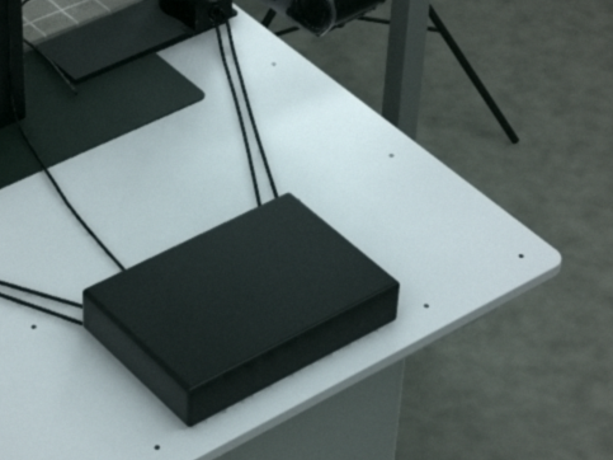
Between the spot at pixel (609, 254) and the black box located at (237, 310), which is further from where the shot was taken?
spot at pixel (609, 254)
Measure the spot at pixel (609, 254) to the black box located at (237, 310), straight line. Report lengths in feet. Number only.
4.8
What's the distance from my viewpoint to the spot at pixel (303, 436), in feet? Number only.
8.4
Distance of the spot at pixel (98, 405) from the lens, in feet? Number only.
7.7
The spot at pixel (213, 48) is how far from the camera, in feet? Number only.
9.3
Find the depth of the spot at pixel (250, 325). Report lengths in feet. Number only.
7.8
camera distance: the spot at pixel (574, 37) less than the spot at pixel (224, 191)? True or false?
False.
